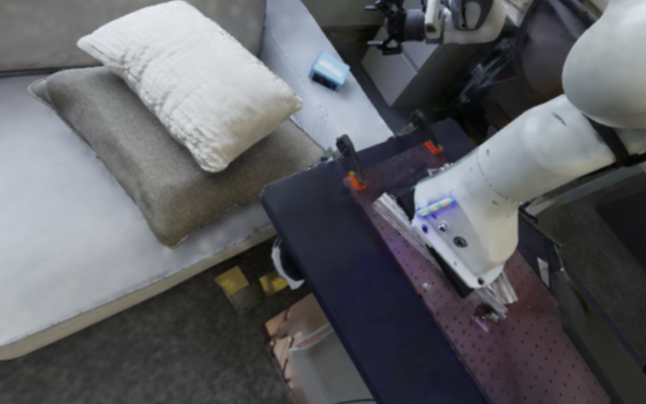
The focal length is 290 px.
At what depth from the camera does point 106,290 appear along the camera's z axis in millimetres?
650

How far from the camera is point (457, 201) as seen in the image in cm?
45.4

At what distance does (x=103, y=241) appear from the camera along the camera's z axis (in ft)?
2.157

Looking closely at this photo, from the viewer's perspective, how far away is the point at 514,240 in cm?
47.9

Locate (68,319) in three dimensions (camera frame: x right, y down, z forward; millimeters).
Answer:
(-516, 240, 616)

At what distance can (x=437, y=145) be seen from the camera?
670mm

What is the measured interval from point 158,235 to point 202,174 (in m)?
0.149

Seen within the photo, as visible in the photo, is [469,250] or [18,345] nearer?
[469,250]

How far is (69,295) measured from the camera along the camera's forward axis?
618 millimetres

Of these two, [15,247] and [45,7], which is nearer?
[15,247]

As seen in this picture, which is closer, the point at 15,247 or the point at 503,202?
the point at 503,202

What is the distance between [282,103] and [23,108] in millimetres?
645

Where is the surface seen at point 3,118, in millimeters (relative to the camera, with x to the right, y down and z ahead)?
(-746, -197, 708)

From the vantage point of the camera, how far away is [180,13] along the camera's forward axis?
0.626 meters

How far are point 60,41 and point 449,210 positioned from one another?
1018 millimetres

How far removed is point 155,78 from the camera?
1.820 feet

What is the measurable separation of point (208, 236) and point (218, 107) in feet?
1.161

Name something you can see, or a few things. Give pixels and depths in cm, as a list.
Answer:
- filing cabinet drawer (394,75): 177.4 cm
- small white pillow (142,47): 56.1 cm
- light blue box (328,66): 101.8 cm
- black orange clamp (428,131): 66.7 cm
